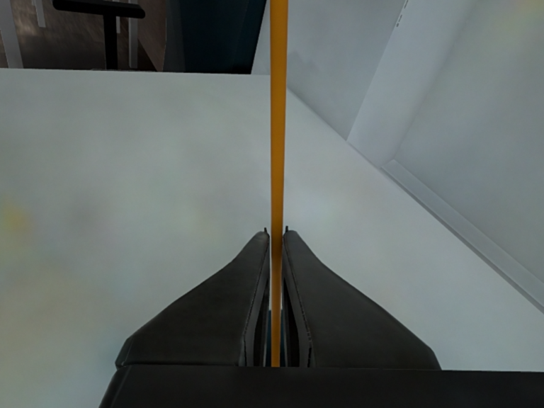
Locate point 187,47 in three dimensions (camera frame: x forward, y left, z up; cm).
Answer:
(111.8, 26.5, 49.1)

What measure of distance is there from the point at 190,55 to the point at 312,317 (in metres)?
1.189

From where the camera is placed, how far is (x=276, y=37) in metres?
0.083

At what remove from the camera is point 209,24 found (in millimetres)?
1021

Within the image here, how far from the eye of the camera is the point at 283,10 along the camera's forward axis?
7.9cm

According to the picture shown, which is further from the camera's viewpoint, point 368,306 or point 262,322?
point 262,322

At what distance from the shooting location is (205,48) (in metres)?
1.055

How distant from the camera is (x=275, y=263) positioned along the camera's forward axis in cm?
13.2

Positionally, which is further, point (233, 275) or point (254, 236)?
point (254, 236)

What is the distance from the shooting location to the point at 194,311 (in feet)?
0.215

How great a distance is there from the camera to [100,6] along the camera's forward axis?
3.838 feet

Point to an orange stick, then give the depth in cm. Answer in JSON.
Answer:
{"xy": [279, 131], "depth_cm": 9.8}

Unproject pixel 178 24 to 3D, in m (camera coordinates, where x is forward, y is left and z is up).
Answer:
(1.131, 0.295, 0.569)

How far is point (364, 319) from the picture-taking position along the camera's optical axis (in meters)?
0.064

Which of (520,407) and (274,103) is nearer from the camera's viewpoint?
(520,407)

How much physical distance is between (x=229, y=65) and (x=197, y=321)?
3.424ft

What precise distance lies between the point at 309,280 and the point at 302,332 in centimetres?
1.5

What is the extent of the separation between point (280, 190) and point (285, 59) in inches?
1.55
